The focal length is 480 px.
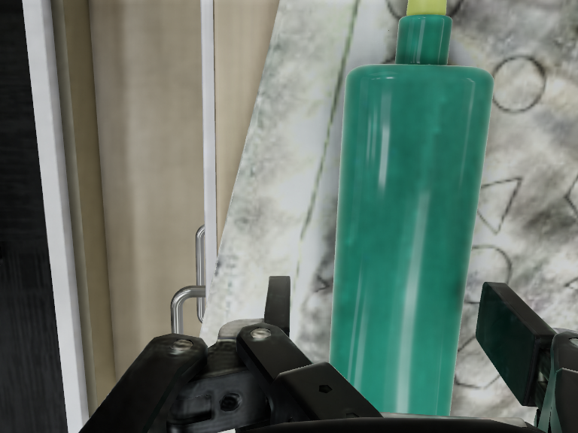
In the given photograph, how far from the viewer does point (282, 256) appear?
0.606 feet

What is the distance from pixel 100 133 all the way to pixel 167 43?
0.14 m

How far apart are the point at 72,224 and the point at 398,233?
472 mm

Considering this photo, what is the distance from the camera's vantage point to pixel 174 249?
2.094 ft

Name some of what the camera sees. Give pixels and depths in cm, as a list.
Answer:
- green bottle (438, 152): 14.5 cm

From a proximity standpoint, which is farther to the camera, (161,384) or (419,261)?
(419,261)

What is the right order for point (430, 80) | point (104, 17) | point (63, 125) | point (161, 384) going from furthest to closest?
1. point (104, 17)
2. point (63, 125)
3. point (430, 80)
4. point (161, 384)

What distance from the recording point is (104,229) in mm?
619

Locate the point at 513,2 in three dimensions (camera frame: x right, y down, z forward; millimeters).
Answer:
(77, -73, 165)

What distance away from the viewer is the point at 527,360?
0.420 feet

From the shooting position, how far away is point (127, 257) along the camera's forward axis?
0.64m

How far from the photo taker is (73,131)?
509 millimetres

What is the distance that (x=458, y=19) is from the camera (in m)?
0.17

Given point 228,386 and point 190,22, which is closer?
point 228,386

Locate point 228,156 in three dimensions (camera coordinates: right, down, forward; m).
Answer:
(-0.022, -0.022, 0.177)

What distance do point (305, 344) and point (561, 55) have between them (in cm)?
14.3

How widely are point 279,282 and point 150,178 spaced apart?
0.49m

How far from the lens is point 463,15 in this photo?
0.543ft
